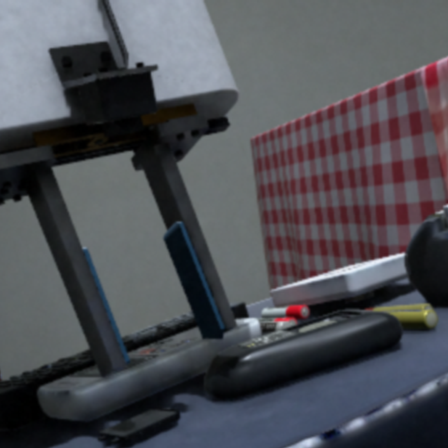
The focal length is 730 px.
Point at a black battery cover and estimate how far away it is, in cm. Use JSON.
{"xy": [126, 432], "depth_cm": 30.7}
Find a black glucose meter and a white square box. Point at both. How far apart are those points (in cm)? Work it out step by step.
Black glucose meter: pixel (347, 331), depth ≈ 34.2 cm
White square box: pixel (358, 283), depth ≈ 46.7 cm
Gap across the image ≈ 4.2 cm
Depth gap = 46.7 − 34.2 = 12.5 cm
Distance = √(gap across the image² + depth gap²) = √(4.2² + 12.5²) = 13.2 cm
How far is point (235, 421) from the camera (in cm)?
30.1
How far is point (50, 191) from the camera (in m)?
0.308
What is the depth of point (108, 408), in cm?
36.9
